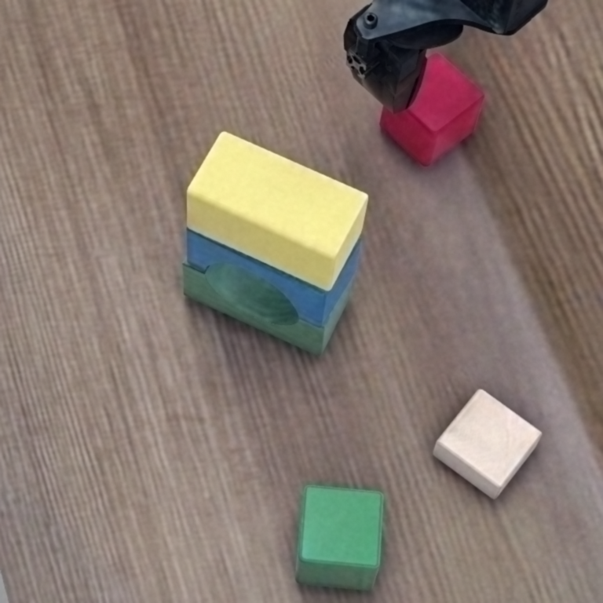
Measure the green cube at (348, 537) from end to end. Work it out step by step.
Real size ≈ 3.0 cm
Edge pixels: (298, 533), (380, 541)
Size in pixels = √((380 - 298)² + (541 - 533)²) = 82 px
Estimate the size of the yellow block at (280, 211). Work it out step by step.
Real size ≈ 6.3 cm
Edge pixels: (196, 174), (354, 245)
Size in pixels = √((354 - 196)² + (245 - 174)²) = 173 px
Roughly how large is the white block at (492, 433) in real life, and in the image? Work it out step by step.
Real size ≈ 3.2 cm
Edge pixels: (461, 476), (511, 410)
Size in pixels = √((511 - 461)² + (476 - 410)²) = 83 px
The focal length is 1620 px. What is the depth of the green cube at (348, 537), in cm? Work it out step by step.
Depth = focal length × real size / size in pixels = 1620 × 3.0 / 82 = 59.3 cm
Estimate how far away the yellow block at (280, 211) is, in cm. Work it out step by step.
Depth = focal length × real size / size in pixels = 1620 × 6.3 / 173 = 59.0 cm
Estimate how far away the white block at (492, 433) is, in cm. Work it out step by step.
Depth = focal length × real size / size in pixels = 1620 × 3.2 / 83 = 62.5 cm
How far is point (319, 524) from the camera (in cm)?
59.0
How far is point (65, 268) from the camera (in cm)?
66.4
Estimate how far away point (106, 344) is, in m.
0.650
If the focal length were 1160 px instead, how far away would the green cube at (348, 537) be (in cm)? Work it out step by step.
Depth = focal length × real size / size in pixels = 1160 × 3.0 / 82 = 42.4 cm
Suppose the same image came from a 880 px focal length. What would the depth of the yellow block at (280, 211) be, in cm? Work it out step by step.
Depth = focal length × real size / size in pixels = 880 × 6.3 / 173 = 32.0 cm
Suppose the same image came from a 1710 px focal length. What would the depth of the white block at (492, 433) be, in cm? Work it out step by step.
Depth = focal length × real size / size in pixels = 1710 × 3.2 / 83 = 65.9 cm
